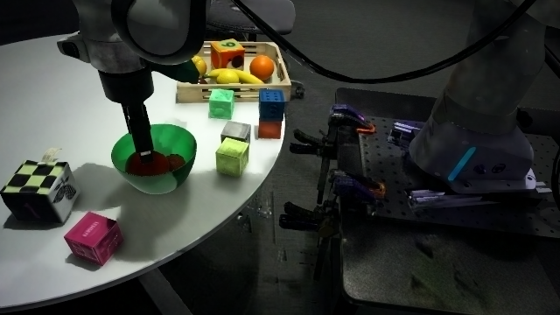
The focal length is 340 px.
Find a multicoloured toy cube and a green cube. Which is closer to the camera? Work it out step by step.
Multicoloured toy cube: pixel (228, 52), depth ≈ 97.1 cm
Green cube: pixel (221, 101), depth ≈ 82.4 cm
Compare the depths: 82.4 < 97.1
Answer: green cube
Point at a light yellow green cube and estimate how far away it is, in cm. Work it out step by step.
Position in the image: (231, 152)
Edges: (227, 174), (236, 140)
Size in pixels = √((236 - 227)² + (174 - 140)²) = 35 px
True size ≈ 7.4 cm
Depth = focal length · true size / size in pixels = 340 · 7.4 / 35 = 71.9 cm
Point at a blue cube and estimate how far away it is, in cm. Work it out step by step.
Position in the image: (268, 105)
Edges: (271, 89), (271, 121)
Size in pixels = 121 - 89 = 32 px
True size ≈ 7.5 cm
Depth = focal length · true size / size in pixels = 340 · 7.5 / 32 = 79.7 cm
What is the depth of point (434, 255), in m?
0.544
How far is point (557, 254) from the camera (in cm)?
56.2
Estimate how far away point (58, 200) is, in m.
0.565
